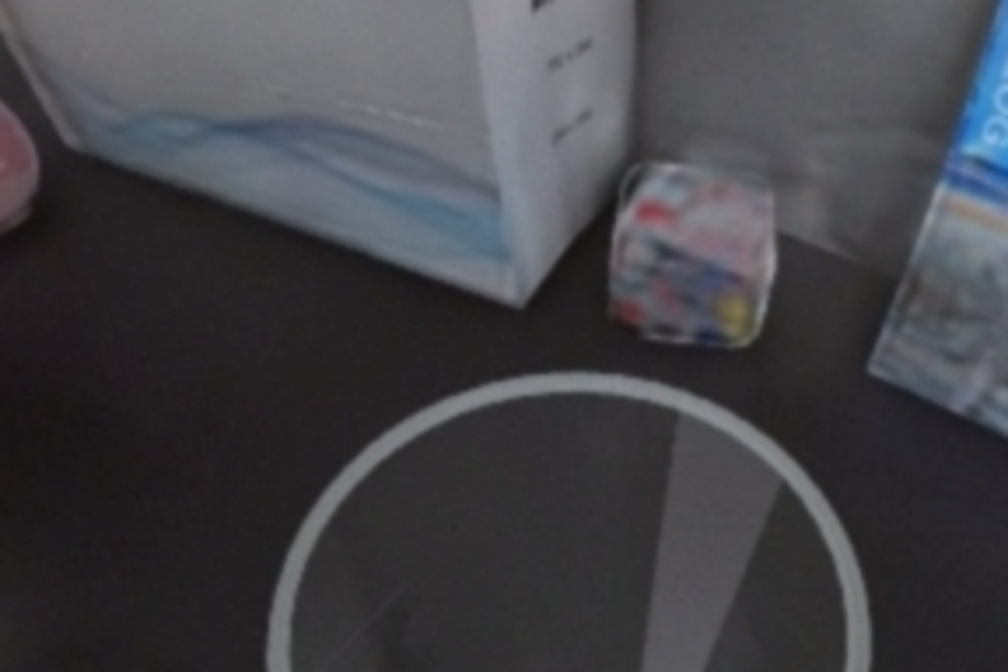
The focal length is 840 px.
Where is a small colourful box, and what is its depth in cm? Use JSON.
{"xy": [698, 281], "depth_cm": 23.4}
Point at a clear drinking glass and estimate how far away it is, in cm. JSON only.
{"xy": [467, 666], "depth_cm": 10.3}
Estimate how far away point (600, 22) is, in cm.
22.8
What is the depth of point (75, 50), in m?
0.25
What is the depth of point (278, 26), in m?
0.20
